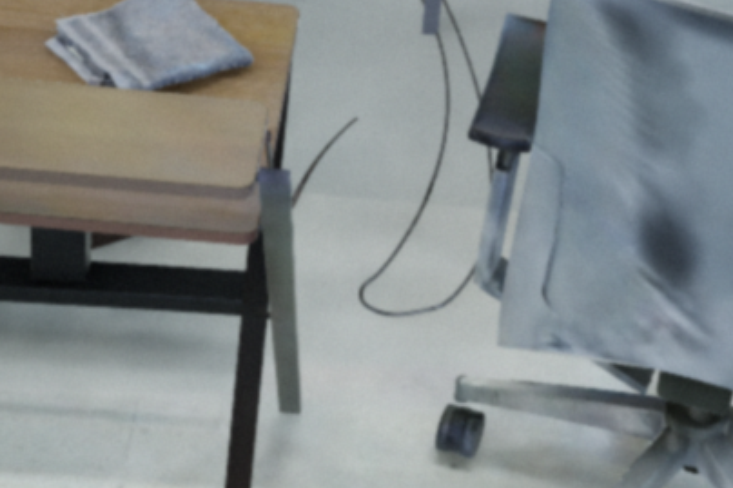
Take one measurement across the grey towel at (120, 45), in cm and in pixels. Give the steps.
Real span ≈ 18.0 cm
Opposite edges: (63, 60), (217, 22)
Span in pixels = √((217 - 63)² + (60 - 22)²) = 159 px
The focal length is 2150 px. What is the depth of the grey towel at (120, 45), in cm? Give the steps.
Depth = focal length · real span / span in pixels = 2150 · 18.0 / 159 = 243.4 cm
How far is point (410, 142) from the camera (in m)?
3.604
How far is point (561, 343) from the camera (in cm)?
252.4
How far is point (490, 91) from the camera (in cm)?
259.5
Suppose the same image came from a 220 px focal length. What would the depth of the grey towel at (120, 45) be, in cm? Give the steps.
Depth = focal length · real span / span in pixels = 220 · 18.0 / 159 = 24.9 cm
